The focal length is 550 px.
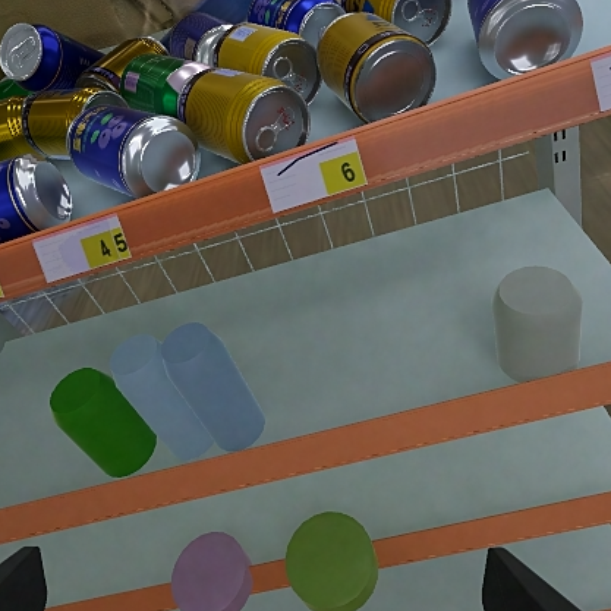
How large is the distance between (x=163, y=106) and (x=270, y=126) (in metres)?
0.12

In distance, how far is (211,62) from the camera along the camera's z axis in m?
0.50

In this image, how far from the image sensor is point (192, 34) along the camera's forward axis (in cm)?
50.7

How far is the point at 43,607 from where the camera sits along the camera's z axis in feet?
0.38

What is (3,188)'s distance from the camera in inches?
15.18

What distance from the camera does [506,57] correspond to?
14.91 inches

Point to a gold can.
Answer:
[361, 75]

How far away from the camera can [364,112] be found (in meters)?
0.39

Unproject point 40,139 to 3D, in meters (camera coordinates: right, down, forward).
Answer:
(-0.249, -0.156, 0.496)

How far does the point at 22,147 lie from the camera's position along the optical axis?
52.5 centimetres

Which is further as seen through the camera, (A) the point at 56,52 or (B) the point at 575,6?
(A) the point at 56,52

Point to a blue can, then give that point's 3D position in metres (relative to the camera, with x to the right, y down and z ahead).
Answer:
[113,153], at (-0.138, -0.110, 0.383)

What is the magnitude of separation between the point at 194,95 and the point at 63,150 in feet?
0.55

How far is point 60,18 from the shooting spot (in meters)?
0.56

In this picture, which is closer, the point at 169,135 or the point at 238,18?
the point at 169,135

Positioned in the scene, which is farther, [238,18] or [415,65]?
[238,18]

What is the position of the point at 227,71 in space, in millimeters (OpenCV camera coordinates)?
(-59, -178, 404)

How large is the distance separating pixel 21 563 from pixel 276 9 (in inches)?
20.04

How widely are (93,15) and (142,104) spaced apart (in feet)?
0.60
